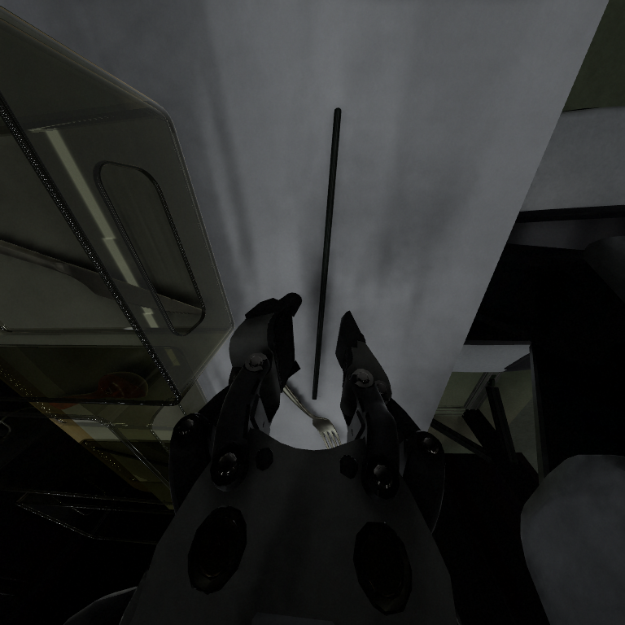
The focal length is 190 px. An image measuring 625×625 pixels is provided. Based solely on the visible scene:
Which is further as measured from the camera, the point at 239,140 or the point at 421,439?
the point at 239,140

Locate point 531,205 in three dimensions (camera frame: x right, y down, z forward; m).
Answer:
(0.400, -0.195, 0.344)

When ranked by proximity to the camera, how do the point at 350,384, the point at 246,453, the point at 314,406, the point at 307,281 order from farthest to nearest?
1. the point at 314,406
2. the point at 307,281
3. the point at 350,384
4. the point at 246,453

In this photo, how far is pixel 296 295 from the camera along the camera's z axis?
0.098 meters

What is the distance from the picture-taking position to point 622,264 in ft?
0.718

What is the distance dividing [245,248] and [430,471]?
155 millimetres

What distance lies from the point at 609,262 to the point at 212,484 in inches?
18.03

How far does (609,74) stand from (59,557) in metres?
2.343

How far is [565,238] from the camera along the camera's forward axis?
477 millimetres

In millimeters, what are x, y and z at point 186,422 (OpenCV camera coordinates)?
(-46, 41, 70)

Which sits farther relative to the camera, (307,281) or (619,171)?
(619,171)

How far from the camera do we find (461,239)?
125mm

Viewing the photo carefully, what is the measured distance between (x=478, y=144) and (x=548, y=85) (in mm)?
31

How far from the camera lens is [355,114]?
0.100 metres

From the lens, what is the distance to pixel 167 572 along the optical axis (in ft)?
0.138

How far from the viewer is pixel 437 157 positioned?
106mm

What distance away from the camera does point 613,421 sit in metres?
0.256
